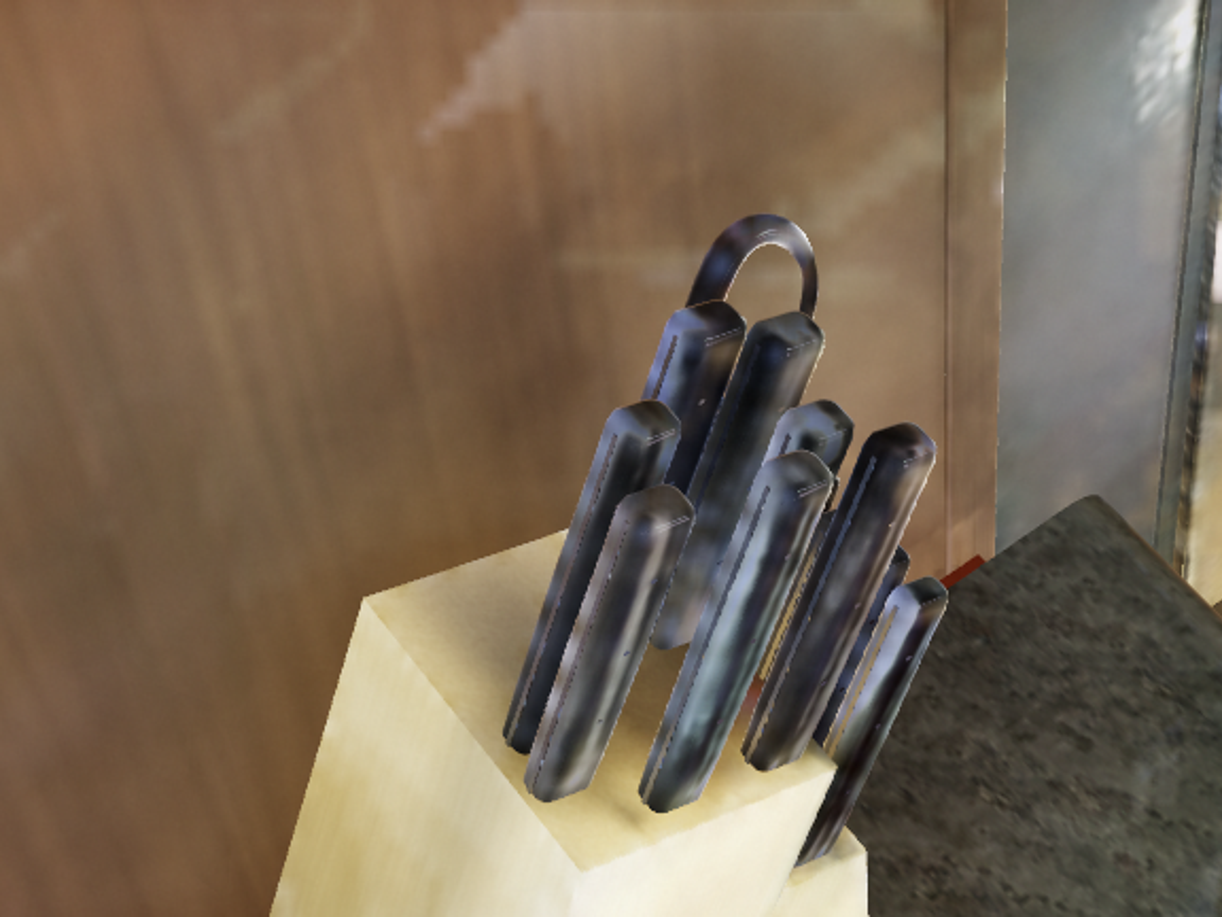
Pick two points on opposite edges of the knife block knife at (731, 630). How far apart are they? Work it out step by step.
Real span ≈ 1.9 cm
Opposite edges: (700, 618), (765, 645)
Span in pixels = sqrt((765 - 700)^2 + (645 - 618)^2) = 70 px
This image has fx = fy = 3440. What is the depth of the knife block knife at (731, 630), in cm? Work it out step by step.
Distance from the camera = focal length * real span / span in pixels = 3440 * 1.9 / 70 = 93.4 cm
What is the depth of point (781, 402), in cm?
91.0
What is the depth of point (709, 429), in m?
0.91
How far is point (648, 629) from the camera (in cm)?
88.0
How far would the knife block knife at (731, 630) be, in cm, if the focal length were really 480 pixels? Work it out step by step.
Distance from the camera = focal length * real span / span in pixels = 480 * 1.9 / 70 = 13.0 cm
